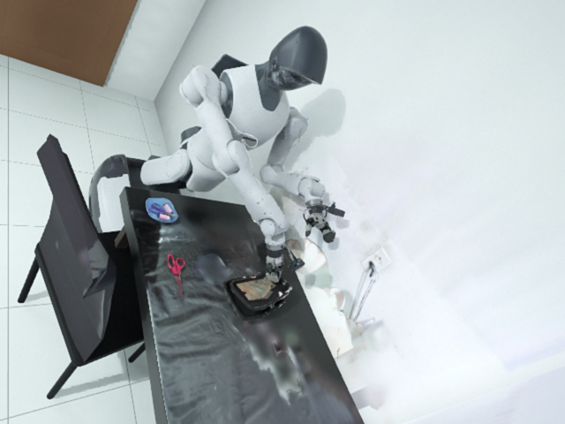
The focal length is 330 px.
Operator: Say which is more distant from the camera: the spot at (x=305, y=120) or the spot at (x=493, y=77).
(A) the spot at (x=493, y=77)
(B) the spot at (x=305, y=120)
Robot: (B) the spot at (x=305, y=120)
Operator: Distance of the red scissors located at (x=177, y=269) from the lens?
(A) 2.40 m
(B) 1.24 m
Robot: (B) 1.24 m
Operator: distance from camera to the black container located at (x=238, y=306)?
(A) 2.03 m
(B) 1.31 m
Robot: (B) 1.31 m
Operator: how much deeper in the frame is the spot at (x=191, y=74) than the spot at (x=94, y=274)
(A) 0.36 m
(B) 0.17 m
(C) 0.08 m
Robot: (A) 0.36 m
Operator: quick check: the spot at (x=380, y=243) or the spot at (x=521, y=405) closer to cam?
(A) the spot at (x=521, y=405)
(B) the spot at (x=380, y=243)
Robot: (A) the spot at (x=521, y=405)
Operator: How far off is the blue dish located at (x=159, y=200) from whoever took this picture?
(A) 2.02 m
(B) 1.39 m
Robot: (B) 1.39 m
